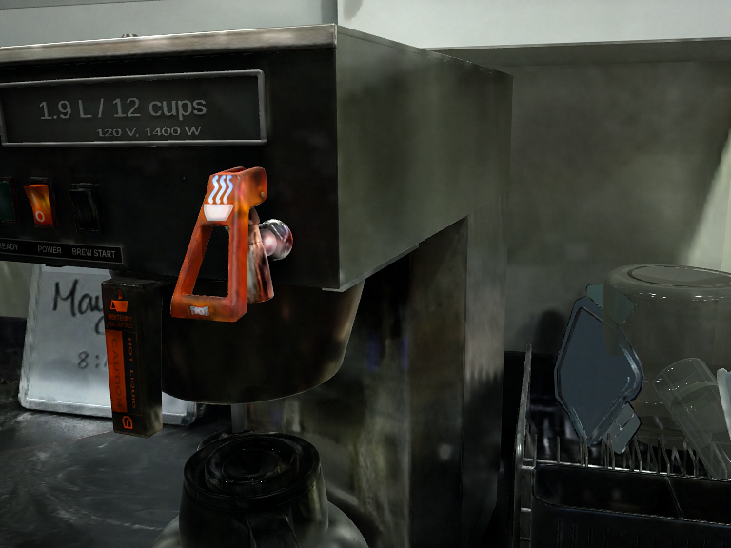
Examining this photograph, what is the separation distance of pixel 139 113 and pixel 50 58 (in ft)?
0.176

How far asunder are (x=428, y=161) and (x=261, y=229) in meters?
0.150

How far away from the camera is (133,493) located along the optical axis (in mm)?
787

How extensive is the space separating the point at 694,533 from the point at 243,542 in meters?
0.282

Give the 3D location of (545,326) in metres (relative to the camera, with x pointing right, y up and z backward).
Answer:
(0.233, -0.068, -0.914)

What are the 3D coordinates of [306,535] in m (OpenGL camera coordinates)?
(-0.037, -0.166, -0.450)

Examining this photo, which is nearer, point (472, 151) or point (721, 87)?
point (472, 151)

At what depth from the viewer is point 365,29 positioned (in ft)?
1.885

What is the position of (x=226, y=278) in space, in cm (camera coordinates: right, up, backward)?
(-6.4, -0.2, -32.3)

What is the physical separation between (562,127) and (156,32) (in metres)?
0.481

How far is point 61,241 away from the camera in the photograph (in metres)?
0.355

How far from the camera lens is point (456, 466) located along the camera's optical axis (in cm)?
56.4

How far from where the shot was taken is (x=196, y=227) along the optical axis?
0.861 feet

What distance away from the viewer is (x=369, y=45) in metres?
0.316

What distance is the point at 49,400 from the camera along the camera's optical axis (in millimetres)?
1001

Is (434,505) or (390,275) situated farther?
(434,505)

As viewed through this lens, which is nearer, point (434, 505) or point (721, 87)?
point (434, 505)

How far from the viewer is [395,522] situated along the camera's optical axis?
0.560m

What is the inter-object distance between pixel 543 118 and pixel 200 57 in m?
0.635

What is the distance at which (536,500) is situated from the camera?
0.474 metres

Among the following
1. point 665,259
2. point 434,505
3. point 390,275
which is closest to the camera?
point 390,275

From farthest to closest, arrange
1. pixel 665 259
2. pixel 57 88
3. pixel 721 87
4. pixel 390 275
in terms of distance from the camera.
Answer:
pixel 665 259, pixel 721 87, pixel 390 275, pixel 57 88

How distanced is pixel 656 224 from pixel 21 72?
2.396ft
